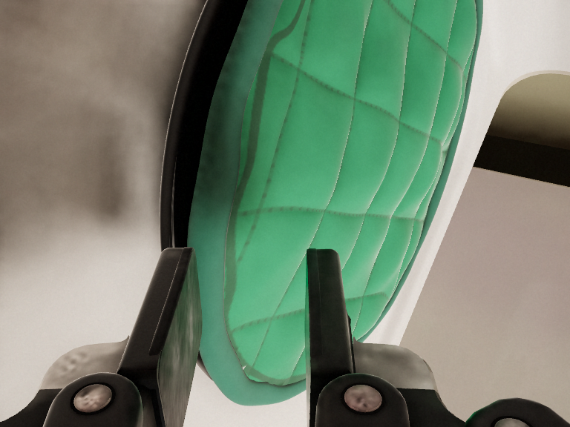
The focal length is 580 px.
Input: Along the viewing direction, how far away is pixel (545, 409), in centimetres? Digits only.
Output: 7.6
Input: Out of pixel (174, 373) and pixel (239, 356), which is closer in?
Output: pixel (174, 373)
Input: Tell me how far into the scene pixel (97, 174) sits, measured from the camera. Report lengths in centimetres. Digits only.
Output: 12.6
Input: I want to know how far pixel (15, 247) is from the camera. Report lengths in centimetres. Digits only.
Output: 11.4
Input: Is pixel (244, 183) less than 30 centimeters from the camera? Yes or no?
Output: Yes.
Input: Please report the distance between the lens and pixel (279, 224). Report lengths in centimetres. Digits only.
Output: 15.3
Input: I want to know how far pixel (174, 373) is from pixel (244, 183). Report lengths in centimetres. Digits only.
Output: 5.4
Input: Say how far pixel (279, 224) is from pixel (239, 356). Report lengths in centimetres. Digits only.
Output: 4.4
